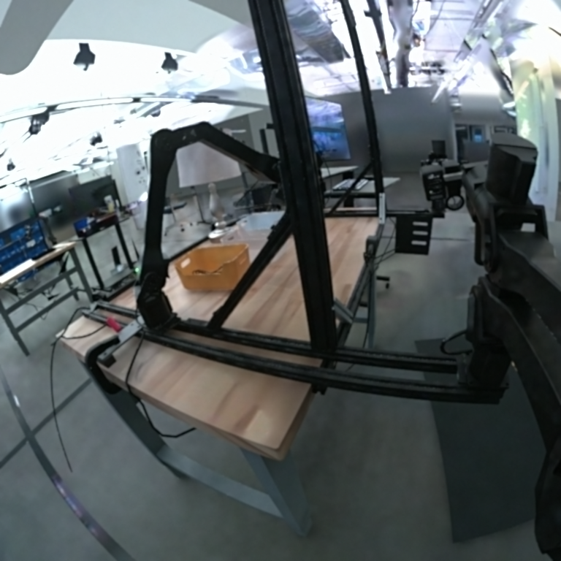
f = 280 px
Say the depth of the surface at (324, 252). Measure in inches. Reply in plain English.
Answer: 14 inches from the camera.
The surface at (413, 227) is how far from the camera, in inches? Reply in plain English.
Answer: Approximately 41 inches.
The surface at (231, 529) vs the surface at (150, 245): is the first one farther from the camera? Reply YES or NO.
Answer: YES
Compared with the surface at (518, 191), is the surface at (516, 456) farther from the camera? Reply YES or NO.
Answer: YES
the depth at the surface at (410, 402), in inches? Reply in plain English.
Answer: Close to 46 inches.
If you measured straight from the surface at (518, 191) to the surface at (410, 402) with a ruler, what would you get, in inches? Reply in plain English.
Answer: It's about 50 inches.
